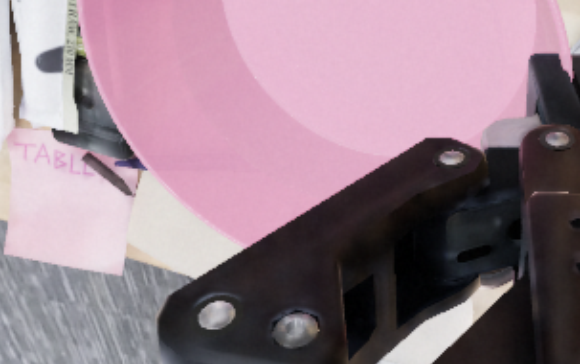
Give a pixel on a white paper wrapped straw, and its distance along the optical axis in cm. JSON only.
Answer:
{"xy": [43, 62], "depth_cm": 35.9}

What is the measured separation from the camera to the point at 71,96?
0.377m

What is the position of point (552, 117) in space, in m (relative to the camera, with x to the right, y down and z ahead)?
(0.048, -0.012, 0.133)

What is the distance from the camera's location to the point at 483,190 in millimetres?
119

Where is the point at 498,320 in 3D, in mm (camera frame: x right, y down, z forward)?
(26, 17, 91)

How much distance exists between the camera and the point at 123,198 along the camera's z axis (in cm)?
42.0

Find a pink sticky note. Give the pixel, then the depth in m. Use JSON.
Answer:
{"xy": [52, 209], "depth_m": 0.439}

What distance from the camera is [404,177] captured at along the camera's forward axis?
0.115m

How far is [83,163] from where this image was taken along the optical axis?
0.424m

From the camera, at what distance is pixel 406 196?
0.110m

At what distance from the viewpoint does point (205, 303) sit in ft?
0.308

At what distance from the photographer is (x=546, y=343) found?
0.255 ft
